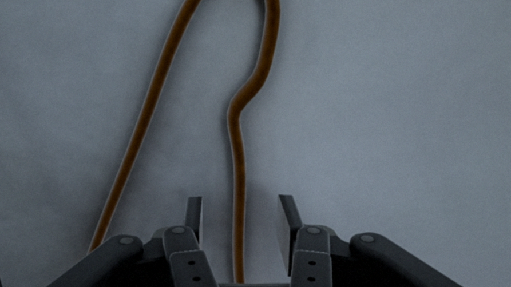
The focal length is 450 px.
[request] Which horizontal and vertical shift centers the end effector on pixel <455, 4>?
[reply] 9.3 cm to the right, 9.6 cm up.
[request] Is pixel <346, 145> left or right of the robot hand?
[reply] Right.
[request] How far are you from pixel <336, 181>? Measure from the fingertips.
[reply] 5.7 cm.
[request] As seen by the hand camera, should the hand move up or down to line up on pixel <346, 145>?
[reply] Up.
